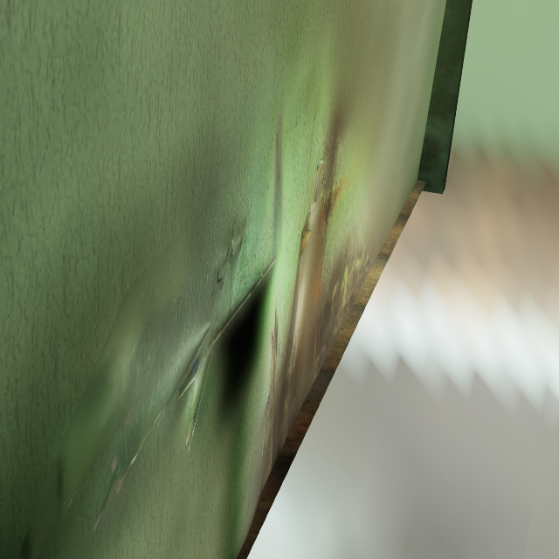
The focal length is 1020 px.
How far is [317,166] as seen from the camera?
2921mm

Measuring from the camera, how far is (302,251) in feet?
9.604
